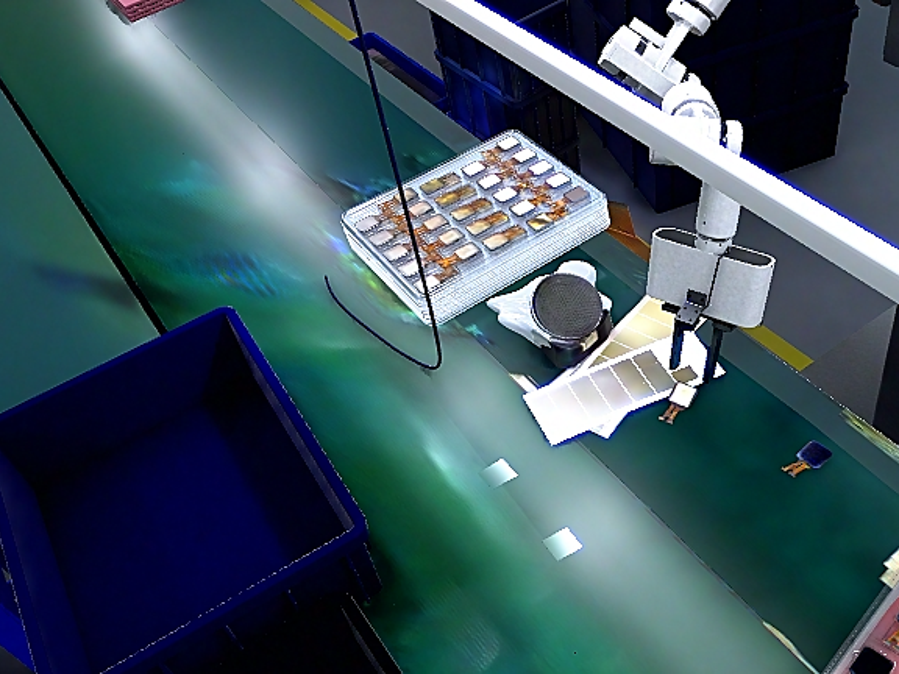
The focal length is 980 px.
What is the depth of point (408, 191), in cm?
177.1
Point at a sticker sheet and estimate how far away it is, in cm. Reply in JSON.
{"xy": [584, 411], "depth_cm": 143.1}
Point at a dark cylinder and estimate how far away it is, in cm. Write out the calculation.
Pixel: (582, 322)
Edges: (536, 278), (579, 363)
Size in the image = √((579 - 536)² + (363 - 278)²) = 95 px
Physical size ≈ 15.1 cm
Depth = focal length · physical size / size in the image = 980 · 15.1 / 95 = 155.8 cm
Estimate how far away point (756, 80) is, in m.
2.625
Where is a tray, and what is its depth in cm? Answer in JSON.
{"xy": [493, 192], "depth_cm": 173.3}
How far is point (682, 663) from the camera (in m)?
1.155
